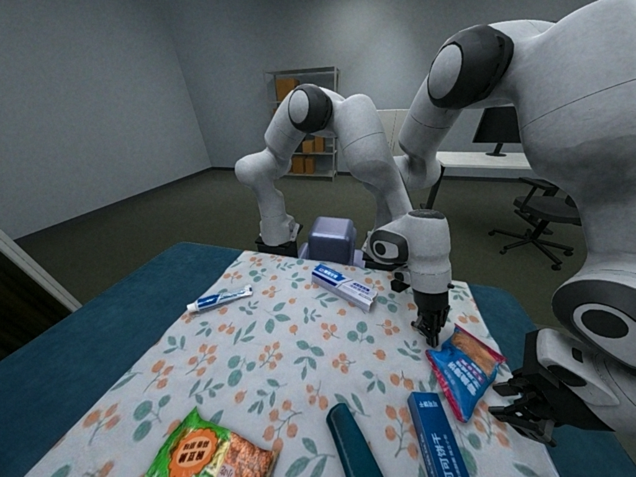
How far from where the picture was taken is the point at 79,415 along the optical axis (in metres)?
0.409

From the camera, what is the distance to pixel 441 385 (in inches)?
16.71

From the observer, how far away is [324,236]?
92.1cm

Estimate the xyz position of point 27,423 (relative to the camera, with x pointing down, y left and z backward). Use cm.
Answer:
(38.0, 59.8, -40.1)

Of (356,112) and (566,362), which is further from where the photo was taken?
(356,112)

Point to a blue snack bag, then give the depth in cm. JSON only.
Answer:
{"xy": [463, 384], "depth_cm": 41.0}

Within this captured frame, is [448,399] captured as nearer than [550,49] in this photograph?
No

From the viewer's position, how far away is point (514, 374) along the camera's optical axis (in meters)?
0.392

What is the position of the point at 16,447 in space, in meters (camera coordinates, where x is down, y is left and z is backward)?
(0.399, 0.575, -0.372)

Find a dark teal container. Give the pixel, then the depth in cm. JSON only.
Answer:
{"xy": [363, 461], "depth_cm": 32.4}

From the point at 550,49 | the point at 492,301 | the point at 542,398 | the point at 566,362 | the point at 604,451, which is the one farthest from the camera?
the point at 492,301

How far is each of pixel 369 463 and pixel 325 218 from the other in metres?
0.870

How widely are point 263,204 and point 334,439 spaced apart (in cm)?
71.7

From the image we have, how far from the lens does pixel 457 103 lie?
31.9cm

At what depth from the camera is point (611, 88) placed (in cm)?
20.3

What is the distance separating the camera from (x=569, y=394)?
0.278 metres

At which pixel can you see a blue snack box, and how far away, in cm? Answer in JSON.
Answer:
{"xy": [443, 455], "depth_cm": 32.0}

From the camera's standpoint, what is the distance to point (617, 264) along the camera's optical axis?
0.270 metres

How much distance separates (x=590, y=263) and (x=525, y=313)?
1.269 feet
